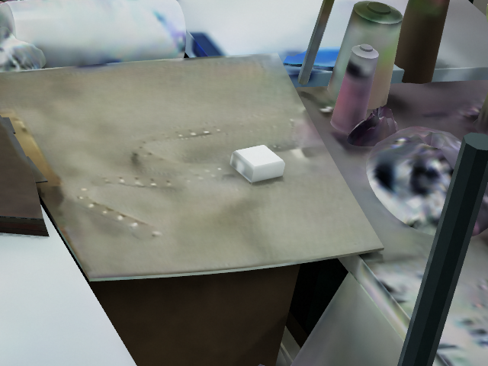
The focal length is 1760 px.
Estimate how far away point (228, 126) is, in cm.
241.1
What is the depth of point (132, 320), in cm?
214.5
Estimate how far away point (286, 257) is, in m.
2.164
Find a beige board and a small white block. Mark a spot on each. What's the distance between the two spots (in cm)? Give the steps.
Beige board: pixel (145, 124), depth ≈ 237.0 cm
Small white block: pixel (255, 158), depth ≈ 230.0 cm
Gap across the image ≈ 15.4 cm
Depth gap = 237.0 - 230.0 = 7.0 cm
Distance = sqrt(gap across the image^2 + depth gap^2) = sqrt(15.4^2 + 7.0^2) = 16.9 cm
